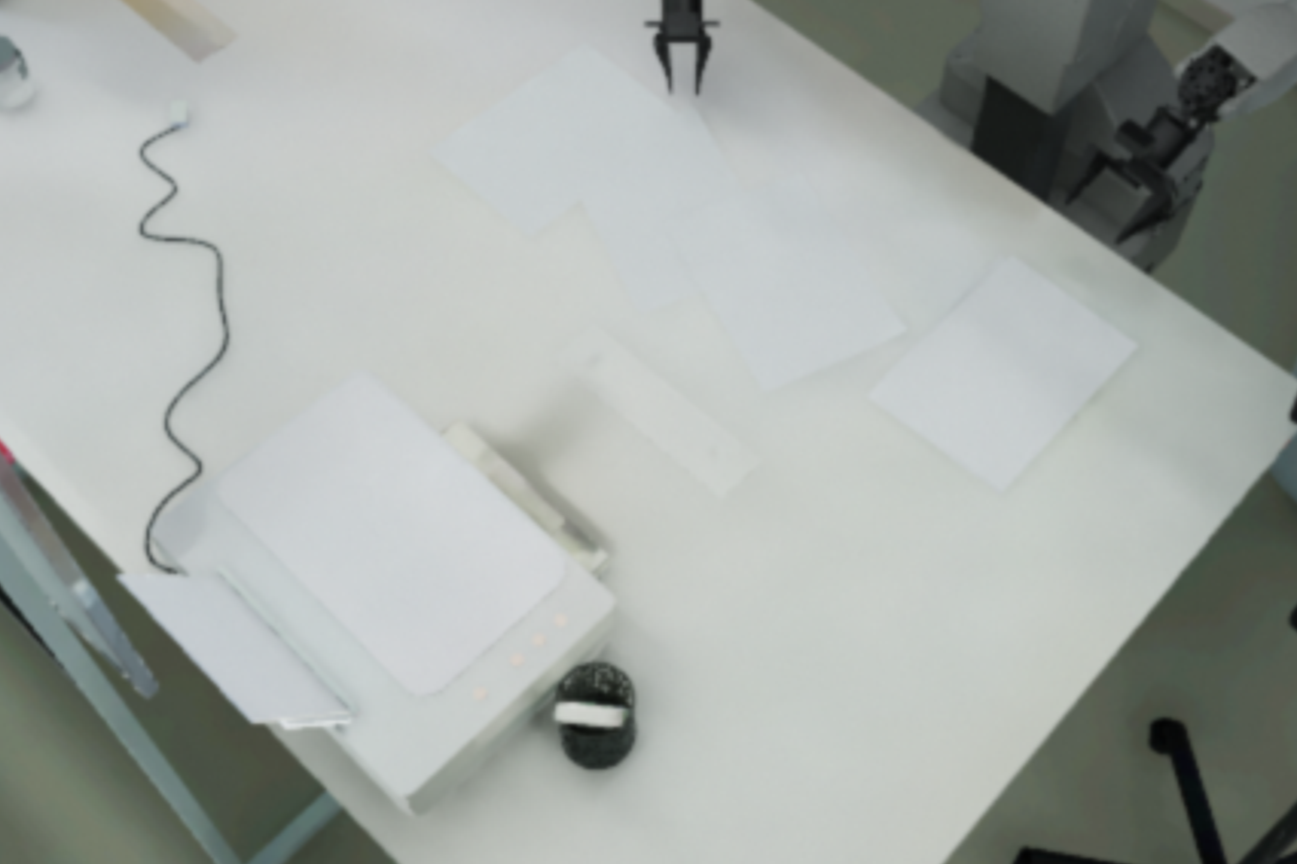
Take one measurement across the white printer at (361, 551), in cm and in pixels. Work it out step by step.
True size ≈ 43.3 cm
Edge pixels: (259, 443), (522, 723)
Apparent size = sqrt((522 - 259)^2 + (723 - 443)^2) = 384 px
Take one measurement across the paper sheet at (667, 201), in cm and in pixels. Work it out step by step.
True size ≈ 20.7 cm
Edge pixels: (601, 235), (730, 171)
Apparent size = sqrt((730 - 601)^2 + (235 - 171)^2) = 144 px
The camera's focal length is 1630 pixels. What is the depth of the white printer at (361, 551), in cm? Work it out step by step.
Distance from the camera = focal length * true size / apparent size = 1630 * 43.3 / 384 = 183.8 cm
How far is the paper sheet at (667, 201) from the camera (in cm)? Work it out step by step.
Distance from the camera = focal length * true size / apparent size = 1630 * 20.7 / 144 = 234.3 cm
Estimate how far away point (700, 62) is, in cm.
224.2
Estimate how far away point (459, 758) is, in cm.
163.7
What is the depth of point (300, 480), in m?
1.78
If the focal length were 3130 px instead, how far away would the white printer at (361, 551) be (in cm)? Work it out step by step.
Distance from the camera = focal length * true size / apparent size = 3130 * 43.3 / 384 = 352.9 cm
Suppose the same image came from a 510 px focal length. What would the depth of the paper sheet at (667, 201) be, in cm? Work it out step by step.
Distance from the camera = focal length * true size / apparent size = 510 * 20.7 / 144 = 73.3 cm
